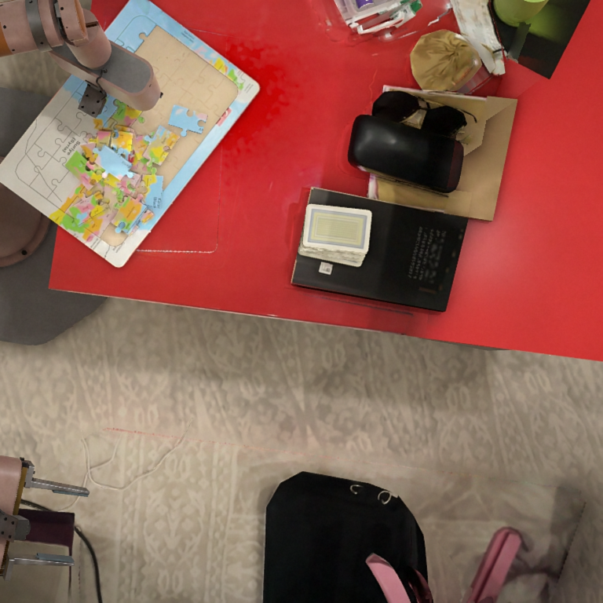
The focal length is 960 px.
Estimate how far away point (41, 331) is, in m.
1.81
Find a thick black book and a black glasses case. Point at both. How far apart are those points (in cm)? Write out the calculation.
Thick black book: at (402, 271), depth ≈ 130.7 cm
Black glasses case: at (423, 153), depth ≈ 129.2 cm
Offset in the image plane ≈ 16.1 cm
Depth offset = 130.7 − 129.2 = 1.5 cm
Distance = √(offset in the image plane² + depth offset²) = √(16.1² + 1.5²) = 16.2 cm
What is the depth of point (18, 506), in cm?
113.0
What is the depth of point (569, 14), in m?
1.36
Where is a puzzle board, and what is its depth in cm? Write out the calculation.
Location: (179, 72)
Opposite edges: (55, 222), (199, 38)
Span in the image = √((199 − 55)² + (222 − 38)²) = 234 px
True span ≈ 32.7 cm
Distance from the camera = focal length × true span ÷ span in the image = 960 × 32.7 ÷ 234 = 134.2 cm
